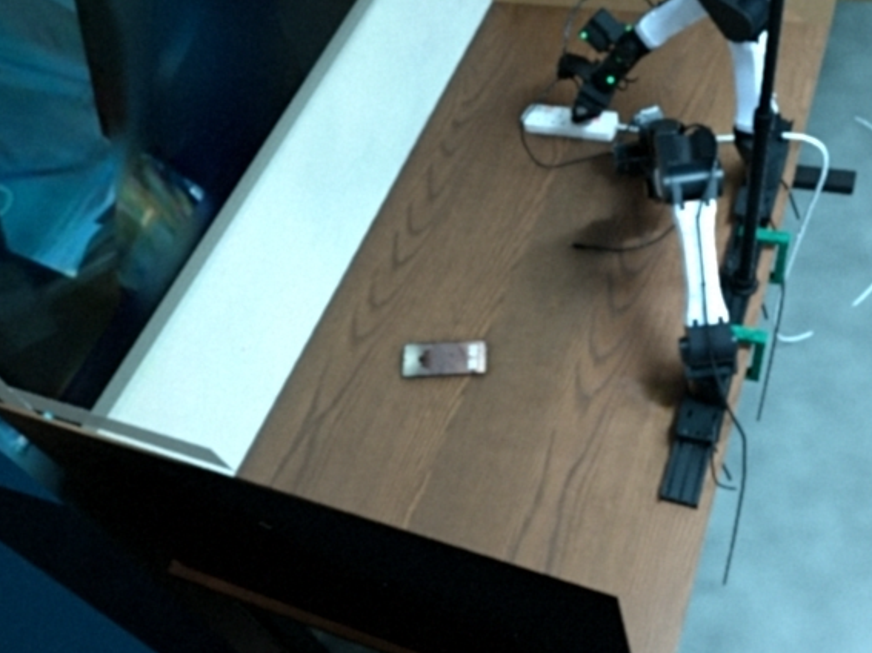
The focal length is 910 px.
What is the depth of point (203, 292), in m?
1.484
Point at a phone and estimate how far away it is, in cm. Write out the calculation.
Position in the image: (416, 360)
Endpoints: (403, 361), (487, 357)
Apparent size = sqrt((487 - 403)**2 + (361 - 357)**2) = 84 px
True size ~ 16.1 cm
Distance = focal length * true size / apparent size = 910 * 16.1 / 84 = 174.4 cm
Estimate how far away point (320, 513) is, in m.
0.920
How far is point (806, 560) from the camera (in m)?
2.133
